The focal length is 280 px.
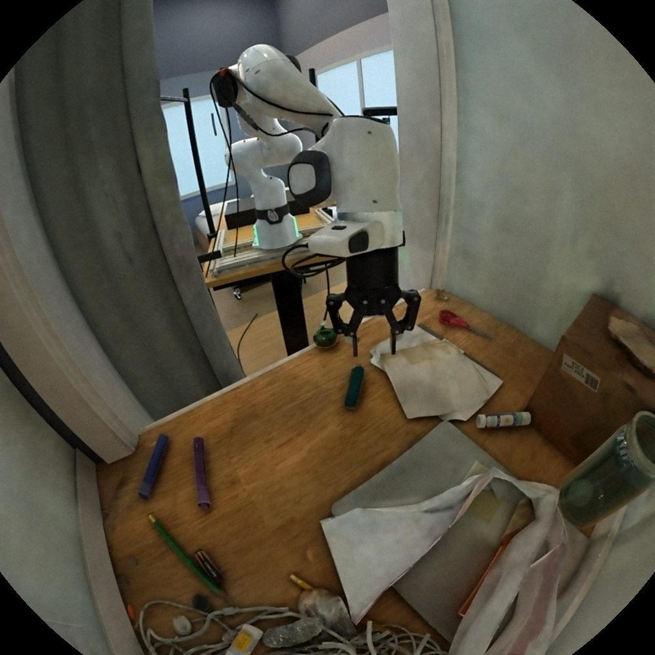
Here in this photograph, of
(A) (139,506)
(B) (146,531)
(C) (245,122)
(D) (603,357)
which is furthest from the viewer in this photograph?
(C) (245,122)

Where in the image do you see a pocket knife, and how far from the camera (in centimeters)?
(350, 396), 44.3 centimeters

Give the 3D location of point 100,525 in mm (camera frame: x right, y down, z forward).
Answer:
(-353, 307, 256)

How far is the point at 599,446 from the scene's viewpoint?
0.243 meters

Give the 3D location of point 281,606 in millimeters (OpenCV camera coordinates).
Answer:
(-53, 323, 208)

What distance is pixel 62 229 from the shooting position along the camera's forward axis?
0.287 metres

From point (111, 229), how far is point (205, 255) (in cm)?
60.5

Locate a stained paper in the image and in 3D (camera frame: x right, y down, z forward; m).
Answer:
(434, 363), at (0.197, 0.065, 0.489)

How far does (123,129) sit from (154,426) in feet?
1.750

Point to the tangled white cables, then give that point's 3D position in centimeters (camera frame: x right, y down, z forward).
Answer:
(377, 639), at (4.8, 30.1, 14.7)

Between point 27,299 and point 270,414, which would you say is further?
point 270,414

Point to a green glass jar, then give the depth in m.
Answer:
(610, 474), 0.167 m

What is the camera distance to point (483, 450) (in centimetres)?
33.5

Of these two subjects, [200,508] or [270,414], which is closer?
[200,508]

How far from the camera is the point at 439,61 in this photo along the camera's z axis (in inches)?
14.28

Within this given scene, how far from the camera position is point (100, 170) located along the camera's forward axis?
290 millimetres

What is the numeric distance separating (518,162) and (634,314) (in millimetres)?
361

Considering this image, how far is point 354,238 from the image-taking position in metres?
0.303

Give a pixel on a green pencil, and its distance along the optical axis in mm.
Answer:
(177, 549), 253 mm

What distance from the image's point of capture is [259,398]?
0.474m

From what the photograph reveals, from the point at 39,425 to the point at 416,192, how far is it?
88.5 centimetres

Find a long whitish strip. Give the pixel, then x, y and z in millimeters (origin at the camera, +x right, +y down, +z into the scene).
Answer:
[378,546], at (56, 239, 239)

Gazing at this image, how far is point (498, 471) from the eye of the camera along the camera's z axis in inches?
10.52
